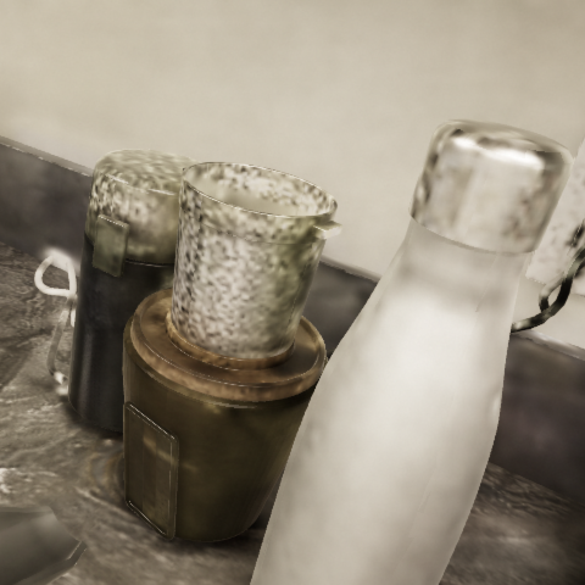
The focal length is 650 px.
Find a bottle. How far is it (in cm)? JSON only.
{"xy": [435, 304], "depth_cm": 20.0}
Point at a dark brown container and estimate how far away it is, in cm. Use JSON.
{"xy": [215, 414], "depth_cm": 31.0}
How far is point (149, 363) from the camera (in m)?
0.323
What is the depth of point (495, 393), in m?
0.212
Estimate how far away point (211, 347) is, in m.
0.322
